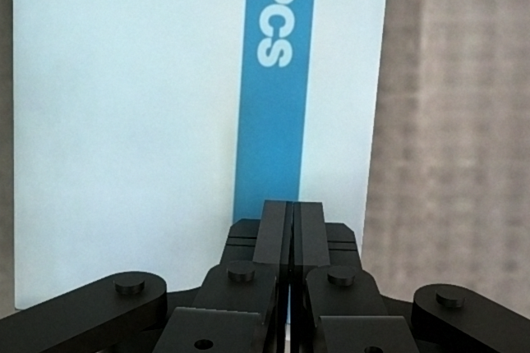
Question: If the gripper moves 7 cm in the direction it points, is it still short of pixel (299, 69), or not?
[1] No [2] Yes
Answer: [1] No

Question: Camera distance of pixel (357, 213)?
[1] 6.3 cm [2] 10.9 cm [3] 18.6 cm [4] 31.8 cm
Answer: [3] 18.6 cm

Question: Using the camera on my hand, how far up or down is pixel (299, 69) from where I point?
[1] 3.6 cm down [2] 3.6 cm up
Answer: [2] 3.6 cm up

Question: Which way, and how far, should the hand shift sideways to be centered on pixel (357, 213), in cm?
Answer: 1.8 cm right

